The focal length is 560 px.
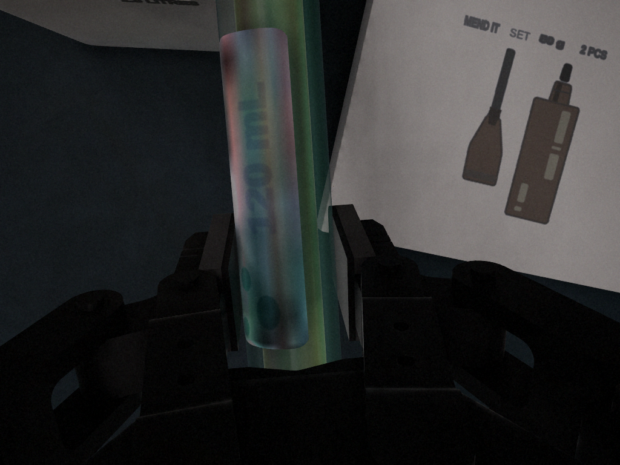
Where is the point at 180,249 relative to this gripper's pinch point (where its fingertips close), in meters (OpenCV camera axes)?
(-0.077, 0.006, 0.204)

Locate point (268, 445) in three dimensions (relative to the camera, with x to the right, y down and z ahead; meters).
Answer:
(-0.006, 0.029, 0.075)

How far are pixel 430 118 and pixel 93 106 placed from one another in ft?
0.665

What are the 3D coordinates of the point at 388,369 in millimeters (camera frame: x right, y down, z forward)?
(11, 19, 80)

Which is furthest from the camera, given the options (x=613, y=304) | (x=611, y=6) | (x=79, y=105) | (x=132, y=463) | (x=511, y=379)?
(x=613, y=304)

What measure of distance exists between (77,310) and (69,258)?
272 mm

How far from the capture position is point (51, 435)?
0.314 feet

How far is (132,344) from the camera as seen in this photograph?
0.110m

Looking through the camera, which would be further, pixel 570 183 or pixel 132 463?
pixel 570 183

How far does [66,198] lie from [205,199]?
0.086 meters

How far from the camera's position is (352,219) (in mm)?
146

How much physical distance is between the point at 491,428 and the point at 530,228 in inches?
10.89

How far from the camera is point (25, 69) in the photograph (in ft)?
1.113

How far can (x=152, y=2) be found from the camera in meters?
0.203

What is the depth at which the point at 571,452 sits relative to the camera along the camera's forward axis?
96mm

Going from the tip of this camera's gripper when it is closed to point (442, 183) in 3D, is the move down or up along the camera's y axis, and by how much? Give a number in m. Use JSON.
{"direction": "up", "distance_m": 0.033}

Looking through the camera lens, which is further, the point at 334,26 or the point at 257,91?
the point at 334,26

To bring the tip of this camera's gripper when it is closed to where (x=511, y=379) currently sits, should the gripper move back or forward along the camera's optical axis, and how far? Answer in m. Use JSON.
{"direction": "back", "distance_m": 0.043}

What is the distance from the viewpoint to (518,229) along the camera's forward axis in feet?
1.084

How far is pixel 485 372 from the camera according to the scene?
0.380ft

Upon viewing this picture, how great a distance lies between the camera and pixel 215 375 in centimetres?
8.0

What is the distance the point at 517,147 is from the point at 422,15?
0.301 feet

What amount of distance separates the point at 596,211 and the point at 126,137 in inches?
11.29

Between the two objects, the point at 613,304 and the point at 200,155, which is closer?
the point at 200,155

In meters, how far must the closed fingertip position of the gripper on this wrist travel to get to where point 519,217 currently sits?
0.216

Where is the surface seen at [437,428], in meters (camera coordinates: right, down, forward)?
(0.015, 0.023, 0.065)

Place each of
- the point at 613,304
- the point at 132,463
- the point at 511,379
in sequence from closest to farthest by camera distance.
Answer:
the point at 132,463 < the point at 511,379 < the point at 613,304
